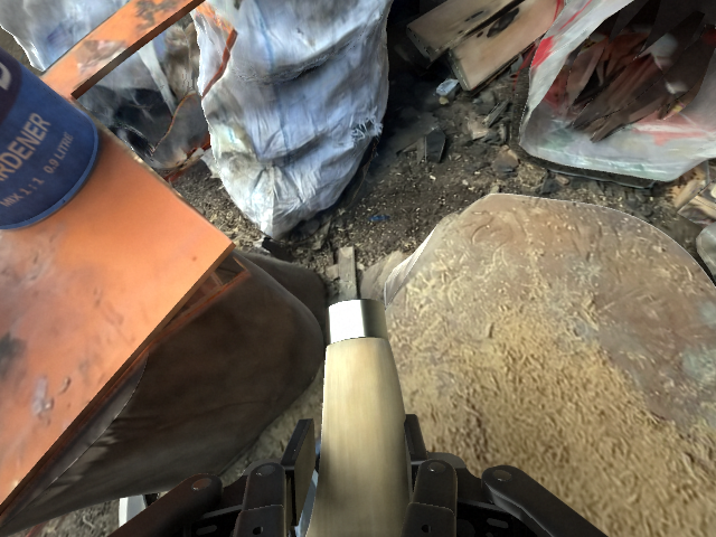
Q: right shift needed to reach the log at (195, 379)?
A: No
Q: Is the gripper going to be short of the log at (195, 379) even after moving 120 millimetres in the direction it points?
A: No
